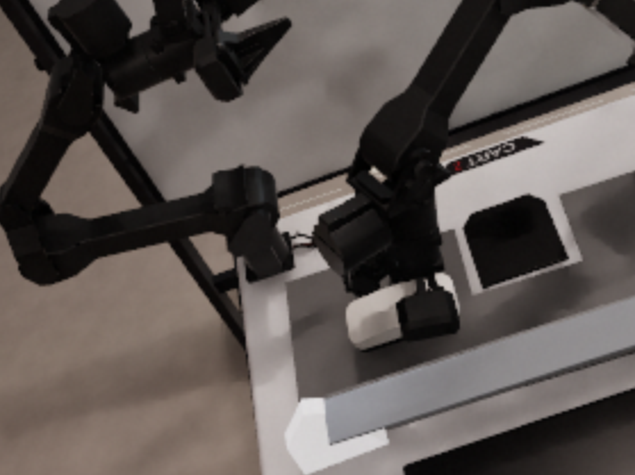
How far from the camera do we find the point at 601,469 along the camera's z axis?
105.5 cm

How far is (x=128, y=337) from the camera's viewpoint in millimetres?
2453

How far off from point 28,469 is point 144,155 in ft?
2.761

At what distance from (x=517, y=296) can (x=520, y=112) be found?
0.695 m

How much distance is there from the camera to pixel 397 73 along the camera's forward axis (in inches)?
69.33

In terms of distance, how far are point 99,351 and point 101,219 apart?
1.159 meters

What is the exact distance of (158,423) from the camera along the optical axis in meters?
2.267

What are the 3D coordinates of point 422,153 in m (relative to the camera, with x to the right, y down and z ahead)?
(0.101, -0.081, 1.037)

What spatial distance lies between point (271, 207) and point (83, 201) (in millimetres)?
1605

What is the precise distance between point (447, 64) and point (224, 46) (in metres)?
0.224

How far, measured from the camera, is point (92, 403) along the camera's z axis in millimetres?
2363

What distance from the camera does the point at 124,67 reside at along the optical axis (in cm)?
114.8

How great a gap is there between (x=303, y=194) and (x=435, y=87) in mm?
1538

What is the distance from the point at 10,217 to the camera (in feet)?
4.201

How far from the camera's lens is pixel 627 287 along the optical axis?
1.195 m

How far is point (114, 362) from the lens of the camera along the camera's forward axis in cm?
241.8

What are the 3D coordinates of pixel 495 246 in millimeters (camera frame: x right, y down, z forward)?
(213, 11, 1297)

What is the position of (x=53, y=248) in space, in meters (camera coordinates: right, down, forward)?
(-0.313, 0.012, 1.321)
